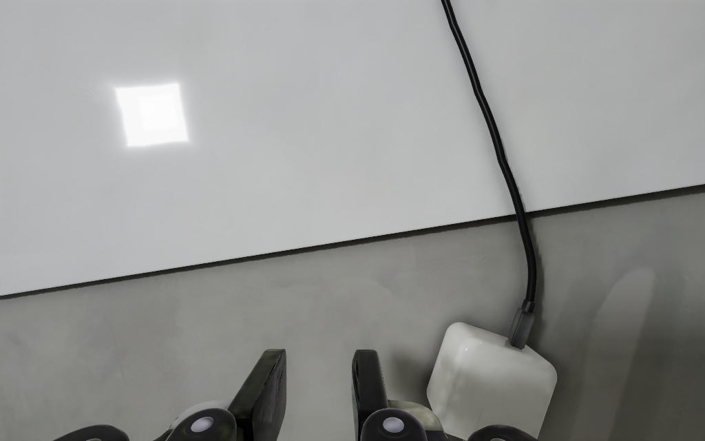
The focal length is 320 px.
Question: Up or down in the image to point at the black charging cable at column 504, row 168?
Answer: up

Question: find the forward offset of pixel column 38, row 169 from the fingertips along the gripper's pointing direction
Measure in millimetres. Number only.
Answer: 59

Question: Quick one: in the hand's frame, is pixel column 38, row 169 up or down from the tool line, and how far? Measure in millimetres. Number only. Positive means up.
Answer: 79

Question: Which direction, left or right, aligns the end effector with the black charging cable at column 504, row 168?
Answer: right

